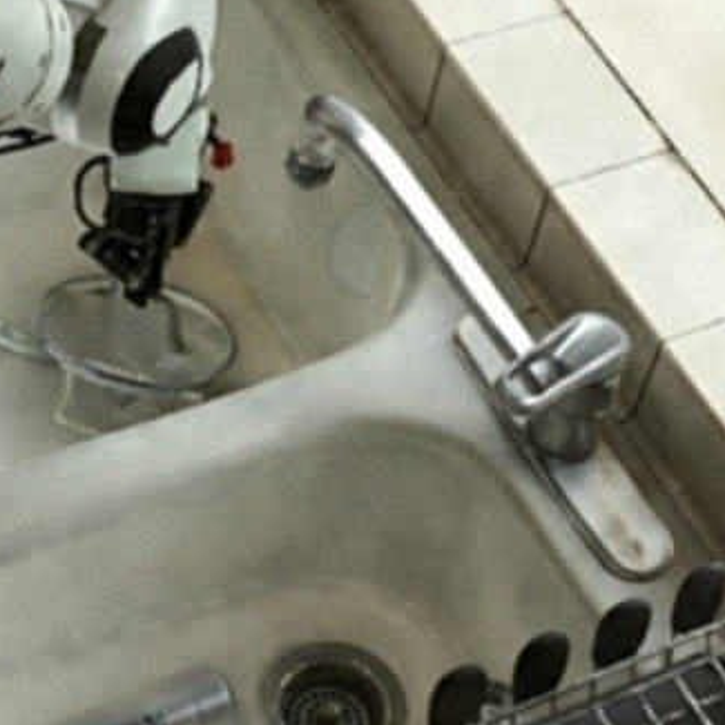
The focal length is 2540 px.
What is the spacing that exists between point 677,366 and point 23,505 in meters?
0.457

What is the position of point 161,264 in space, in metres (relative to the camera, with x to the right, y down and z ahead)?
(-0.161, -0.079, 2.052)

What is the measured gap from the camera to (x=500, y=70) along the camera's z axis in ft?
6.257

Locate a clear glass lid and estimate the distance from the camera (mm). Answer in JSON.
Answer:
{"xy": [146, 351], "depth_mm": 2043}

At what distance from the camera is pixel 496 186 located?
6.265 ft

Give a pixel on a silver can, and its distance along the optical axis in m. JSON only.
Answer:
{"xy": [208, 703], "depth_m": 1.798}

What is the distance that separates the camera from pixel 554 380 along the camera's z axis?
173.3 centimetres

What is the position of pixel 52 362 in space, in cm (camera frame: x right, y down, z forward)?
(-25.5, 0.0, 209.4)

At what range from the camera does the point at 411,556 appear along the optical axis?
190.0cm

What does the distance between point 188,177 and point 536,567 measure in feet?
1.276

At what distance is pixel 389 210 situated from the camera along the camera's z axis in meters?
1.936

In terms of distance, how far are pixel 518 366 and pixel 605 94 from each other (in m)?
0.349

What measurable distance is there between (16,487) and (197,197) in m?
0.397

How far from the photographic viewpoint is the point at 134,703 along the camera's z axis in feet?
5.846

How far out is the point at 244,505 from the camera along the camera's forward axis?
6.013 ft

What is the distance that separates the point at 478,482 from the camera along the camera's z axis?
1.802m
